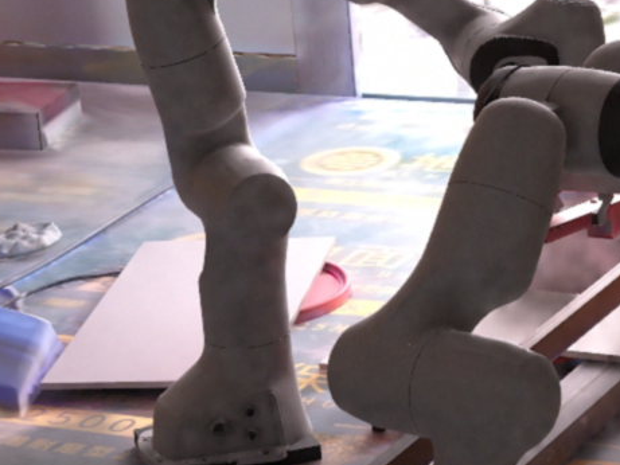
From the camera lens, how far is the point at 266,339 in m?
3.426

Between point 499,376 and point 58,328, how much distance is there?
1514 mm

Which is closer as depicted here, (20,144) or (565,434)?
(565,434)

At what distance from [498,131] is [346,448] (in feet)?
2.873

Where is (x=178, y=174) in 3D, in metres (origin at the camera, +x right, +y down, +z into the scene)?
(-0.165, -0.073, 3.421)

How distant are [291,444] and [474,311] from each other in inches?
30.36

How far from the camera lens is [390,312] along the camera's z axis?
2.709 meters

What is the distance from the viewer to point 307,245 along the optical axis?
4.209 metres

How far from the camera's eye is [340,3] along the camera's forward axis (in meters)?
5.093

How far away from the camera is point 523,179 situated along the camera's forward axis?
106.25 inches

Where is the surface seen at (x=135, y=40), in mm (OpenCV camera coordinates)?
(-212, -232, 3317)

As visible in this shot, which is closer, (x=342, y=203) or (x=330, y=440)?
(x=330, y=440)

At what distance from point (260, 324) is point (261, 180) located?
0.212m

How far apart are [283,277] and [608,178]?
1.394 ft

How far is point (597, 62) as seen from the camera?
2.879m

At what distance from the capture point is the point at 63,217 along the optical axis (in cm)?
456.1

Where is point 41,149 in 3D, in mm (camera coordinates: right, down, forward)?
(-487, -150, 4965)

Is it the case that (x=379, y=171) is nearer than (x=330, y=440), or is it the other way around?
(x=330, y=440)

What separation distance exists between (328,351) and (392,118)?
1.208 meters

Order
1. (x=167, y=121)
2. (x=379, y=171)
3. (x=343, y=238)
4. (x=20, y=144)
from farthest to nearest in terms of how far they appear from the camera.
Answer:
(x=20, y=144)
(x=379, y=171)
(x=343, y=238)
(x=167, y=121)

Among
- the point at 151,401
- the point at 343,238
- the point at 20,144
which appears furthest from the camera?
the point at 20,144

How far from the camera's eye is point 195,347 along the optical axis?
3.820m

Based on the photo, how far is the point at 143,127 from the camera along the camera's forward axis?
5064mm
